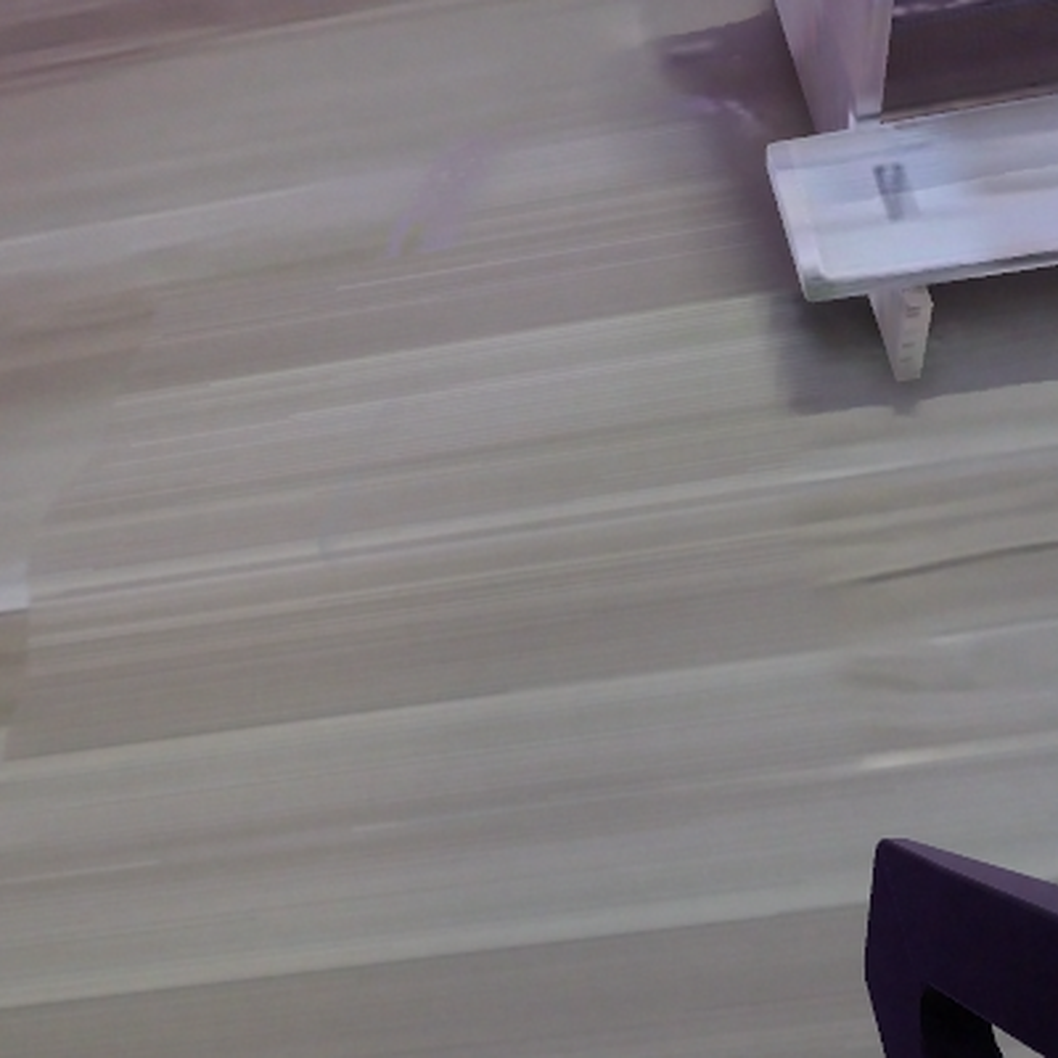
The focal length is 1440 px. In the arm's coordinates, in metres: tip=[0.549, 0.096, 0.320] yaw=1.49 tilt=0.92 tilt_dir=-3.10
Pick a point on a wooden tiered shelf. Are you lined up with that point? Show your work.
Wooden tiered shelf: pixel (871, 223)
Spot straight below the gripper: below the image
Gap right in the image ≈ 0.105 m
Gap up in the image ≈ 0.285 m
Image right, in the arm's axes = (cos(yaw), sin(yaw)) = (cos(1.49), sin(1.49)) = (0.081, 0.997)
Image up, in the arm's axes = (-sin(yaw), cos(yaw)) = (-0.997, 0.081)
Move = gap right × image right + gap up × image up = 0.105 × (0.081, 0.997) + 0.285 × (-0.997, 0.081) = (-0.276, 0.128) m
New position = tip + move = (0.549, 0.096) + (-0.276, 0.128) = (0.273, 0.224) m
Distance to move = √((-0.276)² + 0.128²) = 0.304 m
Lined up (within 0.02 m)? 0.304 ≥ 0.02, so no
